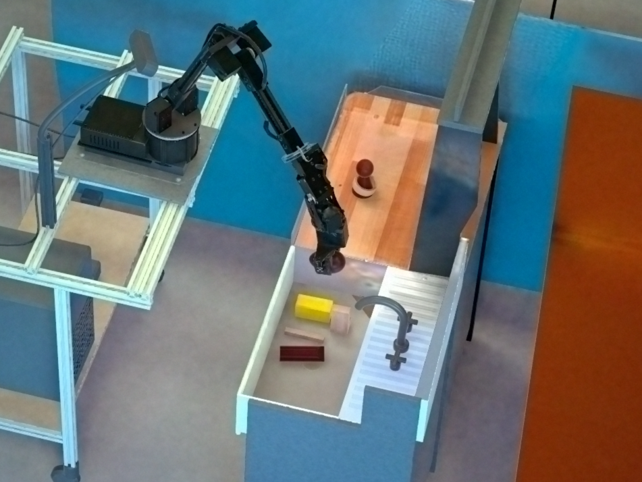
Relative to the camera, the yellow block at <309, 304> sits at a depth of 3.89m.
Relative to the camera, pixel <516, 363> sits at a depth of 4.45m.
The depth of pixel <357, 30> is 4.15m.
The distance from the camera to pixel <453, 4> is 4.07m.
